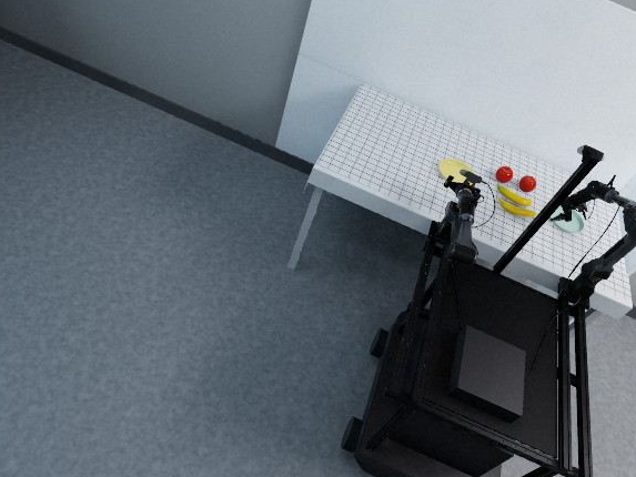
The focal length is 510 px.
### Estimate, in the real 3D scene, the distance from the surface at (215, 432) to the dark grey box near (494, 373). Round it.
They're about 1.2 meters apart.

### Judging from the image, how far is the surface at (318, 438) from the surface at (367, 1)? Round it.
2.0 meters

### how far away is the dark grey box near (494, 373) from the camera in this shot
Round it.
I'd say 1.7 meters.

### What's the depth of the surface at (301, 436) in this frame? Round it.
The surface at (301, 436) sits about 2.2 meters away.

### Checking: how far is the surface at (318, 438) from my camera right now? Round it.
Depth: 2.2 meters.

### Looking at this photo, what's the depth of the surface at (492, 146)? Round it.
Around 2.7 meters.

### What's the as-the-crow-flies distance from the surface at (492, 146) to the surface at (532, 396)? Round it.
Close to 1.4 meters.

